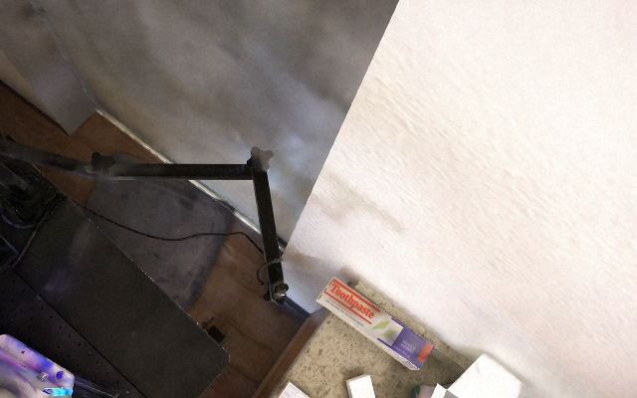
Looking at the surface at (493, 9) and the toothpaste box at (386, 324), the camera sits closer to the surface at (493, 9).
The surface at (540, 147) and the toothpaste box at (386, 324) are 60.2 cm apart.
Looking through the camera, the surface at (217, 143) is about 134.0 cm away.
